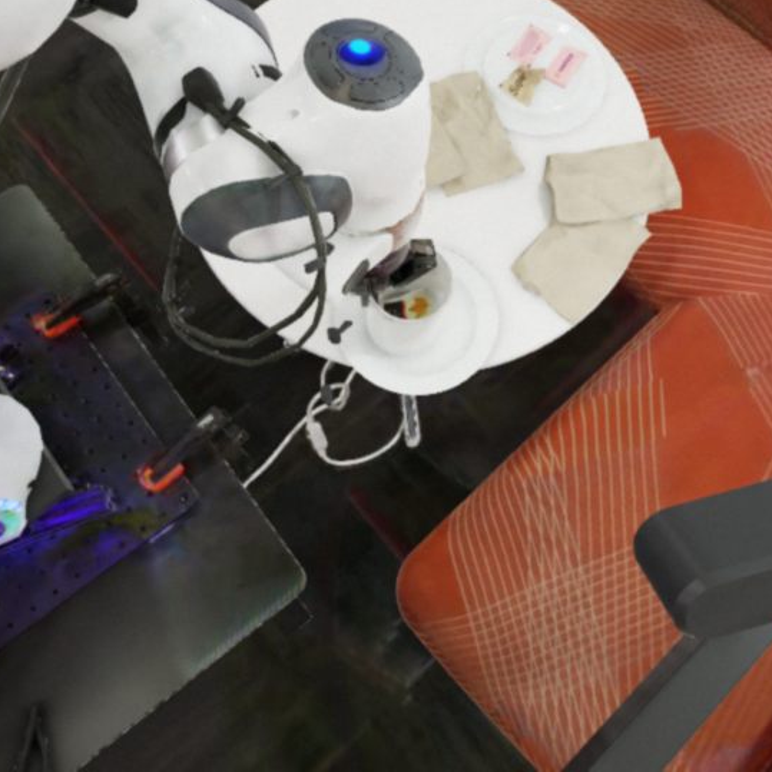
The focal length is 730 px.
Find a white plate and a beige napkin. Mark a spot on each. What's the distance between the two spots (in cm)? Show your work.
White plate: pixel (487, 53), depth ≈ 96.3 cm
Beige napkin: pixel (652, 181), depth ≈ 92.2 cm
Difference in the image plane ≈ 27.0 cm
Depth difference = 96.3 - 92.2 = 4.1 cm
Distance = √(difference in the image plane² + depth difference²) = √(27.0² + 4.1²) = 27.3 cm
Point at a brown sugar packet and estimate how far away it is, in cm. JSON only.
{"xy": [522, 79], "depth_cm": 94.2}
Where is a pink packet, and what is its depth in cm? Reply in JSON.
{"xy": [532, 47], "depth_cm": 96.3}
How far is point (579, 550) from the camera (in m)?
1.04
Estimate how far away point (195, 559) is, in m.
0.76
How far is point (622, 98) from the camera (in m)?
0.97
